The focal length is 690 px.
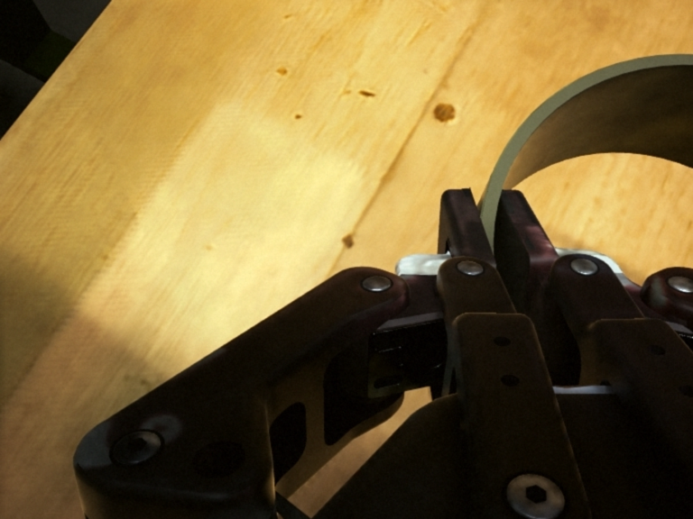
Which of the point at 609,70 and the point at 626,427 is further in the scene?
the point at 609,70

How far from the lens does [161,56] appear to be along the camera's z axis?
29.3cm

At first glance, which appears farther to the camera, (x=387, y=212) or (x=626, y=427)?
(x=387, y=212)

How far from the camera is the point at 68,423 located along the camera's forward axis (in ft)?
0.810

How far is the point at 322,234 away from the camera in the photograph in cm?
27.1

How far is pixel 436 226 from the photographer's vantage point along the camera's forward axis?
273mm

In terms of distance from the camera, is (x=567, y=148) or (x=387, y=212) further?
(x=387, y=212)

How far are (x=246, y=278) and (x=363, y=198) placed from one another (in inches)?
2.19

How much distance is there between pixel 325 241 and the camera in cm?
27.0

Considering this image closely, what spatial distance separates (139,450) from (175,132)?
0.218 metres

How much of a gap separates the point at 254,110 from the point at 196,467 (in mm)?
221

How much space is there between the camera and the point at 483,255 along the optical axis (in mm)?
134

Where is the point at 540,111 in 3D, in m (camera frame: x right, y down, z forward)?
(0.044, -0.033, 0.156)

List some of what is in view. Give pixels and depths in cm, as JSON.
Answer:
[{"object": "short open cylinder", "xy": [565, 129], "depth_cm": 17.8}]

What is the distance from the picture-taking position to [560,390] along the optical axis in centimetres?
9.9

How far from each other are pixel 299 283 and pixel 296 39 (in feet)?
0.355

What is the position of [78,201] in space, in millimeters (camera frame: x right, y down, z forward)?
(-105, -23, 272)

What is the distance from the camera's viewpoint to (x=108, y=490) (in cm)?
7.9
